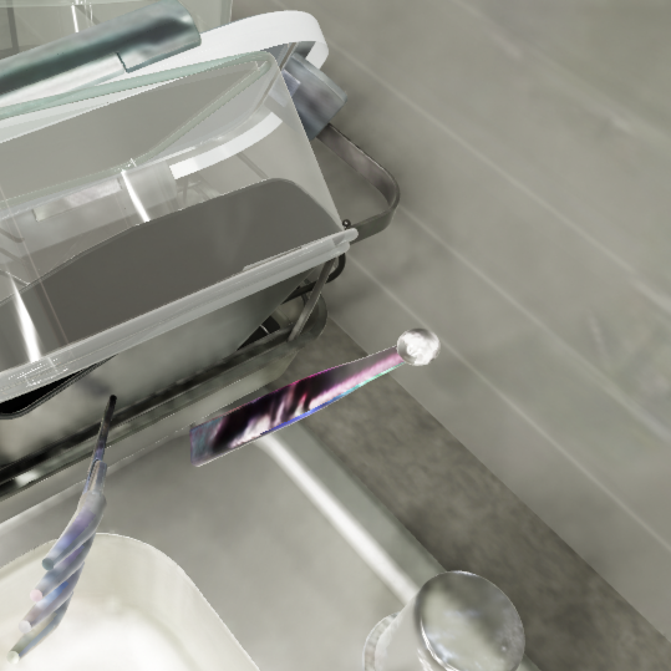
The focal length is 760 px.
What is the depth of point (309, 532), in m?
0.35
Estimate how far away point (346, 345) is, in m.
0.43
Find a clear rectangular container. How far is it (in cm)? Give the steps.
Position in the image: (102, 198)
Edges: (44, 97), (141, 342)
Apparent span = sqrt((141 - 44)^2 + (342 - 97)^2) = 264 px
Real span: about 7.0 cm
Distance from the camera = focal length * real span / apparent span = 760 * 7.0 / 264 = 20.2 cm
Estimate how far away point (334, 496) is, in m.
0.36
